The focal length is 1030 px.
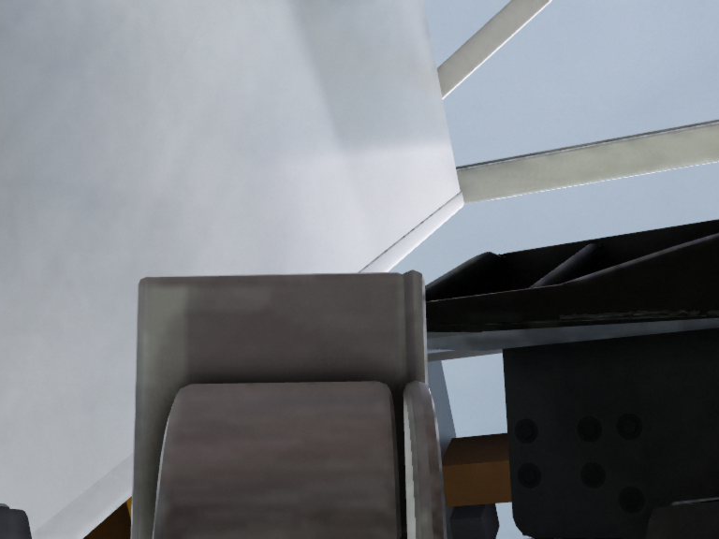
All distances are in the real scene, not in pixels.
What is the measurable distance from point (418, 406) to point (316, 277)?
0.064 ft

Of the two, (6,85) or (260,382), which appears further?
(6,85)

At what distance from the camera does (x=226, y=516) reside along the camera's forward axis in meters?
0.090

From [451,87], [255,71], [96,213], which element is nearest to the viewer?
[96,213]

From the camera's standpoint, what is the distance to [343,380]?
10.7cm

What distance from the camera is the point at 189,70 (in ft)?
1.291

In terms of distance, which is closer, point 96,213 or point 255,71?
point 96,213

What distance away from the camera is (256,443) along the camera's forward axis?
94 millimetres

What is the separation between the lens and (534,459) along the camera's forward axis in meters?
0.220

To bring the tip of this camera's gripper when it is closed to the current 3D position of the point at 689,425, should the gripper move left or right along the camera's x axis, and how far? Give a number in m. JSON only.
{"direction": "right", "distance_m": 0.067}

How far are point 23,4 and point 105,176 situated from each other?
0.058 meters

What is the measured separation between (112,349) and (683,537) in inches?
9.82

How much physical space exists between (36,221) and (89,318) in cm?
3.5

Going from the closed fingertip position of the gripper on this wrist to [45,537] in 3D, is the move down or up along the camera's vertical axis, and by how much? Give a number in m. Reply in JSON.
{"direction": "down", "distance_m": 0.051}

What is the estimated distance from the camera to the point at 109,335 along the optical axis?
31.1cm

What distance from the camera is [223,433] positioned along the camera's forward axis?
0.095 metres

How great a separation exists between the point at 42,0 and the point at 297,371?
0.767ft

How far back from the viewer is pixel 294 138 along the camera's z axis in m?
0.494

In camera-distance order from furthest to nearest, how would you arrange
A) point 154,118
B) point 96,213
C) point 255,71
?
point 255,71
point 154,118
point 96,213

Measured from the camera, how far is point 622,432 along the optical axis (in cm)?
21.1

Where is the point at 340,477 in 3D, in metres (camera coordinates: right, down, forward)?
(-0.002, 0.019, 0.092)

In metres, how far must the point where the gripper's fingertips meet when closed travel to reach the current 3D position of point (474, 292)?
0.122

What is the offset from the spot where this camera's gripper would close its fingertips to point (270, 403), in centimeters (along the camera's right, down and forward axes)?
(-0.6, -0.6, 0.7)

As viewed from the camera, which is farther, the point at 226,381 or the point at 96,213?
the point at 96,213

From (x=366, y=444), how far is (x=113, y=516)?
1.354 metres

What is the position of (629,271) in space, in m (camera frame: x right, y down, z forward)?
(0.044, 0.000, 0.169)

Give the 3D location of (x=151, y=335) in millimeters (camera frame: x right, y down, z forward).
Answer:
(-22, 7, 108)
